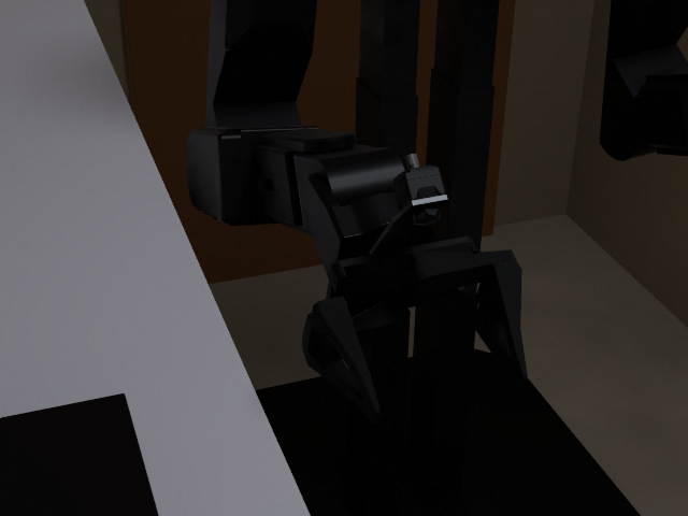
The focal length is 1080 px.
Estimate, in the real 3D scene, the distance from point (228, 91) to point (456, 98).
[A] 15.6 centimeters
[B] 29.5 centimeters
[B]
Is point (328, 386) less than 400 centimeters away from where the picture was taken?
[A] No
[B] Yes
[B]
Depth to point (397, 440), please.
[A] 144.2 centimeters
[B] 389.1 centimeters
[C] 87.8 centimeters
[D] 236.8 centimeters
[A]
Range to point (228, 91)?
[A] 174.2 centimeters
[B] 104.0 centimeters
[B]
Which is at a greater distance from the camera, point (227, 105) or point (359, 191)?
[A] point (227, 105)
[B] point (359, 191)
[A]
